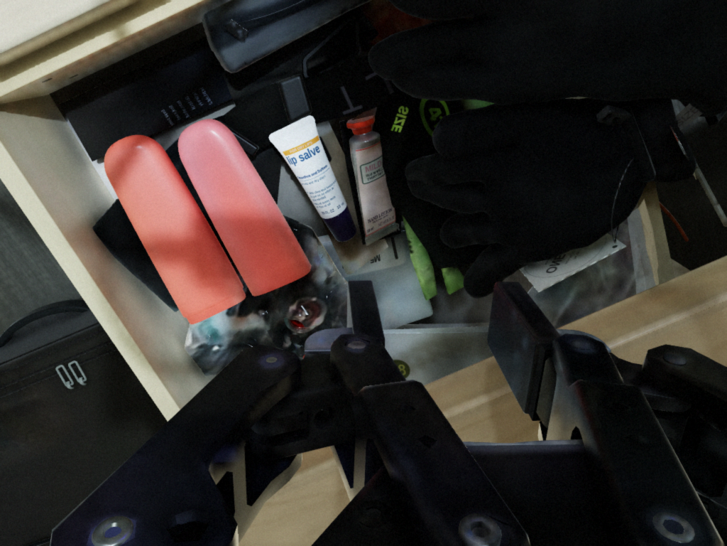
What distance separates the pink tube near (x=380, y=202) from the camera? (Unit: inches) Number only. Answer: 14.6
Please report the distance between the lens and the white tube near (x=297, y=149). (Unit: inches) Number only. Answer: 13.2
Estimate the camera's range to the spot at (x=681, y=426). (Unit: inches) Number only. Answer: 4.8
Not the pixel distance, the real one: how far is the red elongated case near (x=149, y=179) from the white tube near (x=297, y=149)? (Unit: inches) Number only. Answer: 3.5
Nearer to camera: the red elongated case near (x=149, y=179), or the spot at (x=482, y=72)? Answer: spot at (x=482, y=72)
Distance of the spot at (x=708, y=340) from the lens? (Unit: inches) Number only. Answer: 8.5
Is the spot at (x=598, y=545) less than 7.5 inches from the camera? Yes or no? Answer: yes
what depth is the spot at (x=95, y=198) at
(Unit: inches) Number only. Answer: 14.3
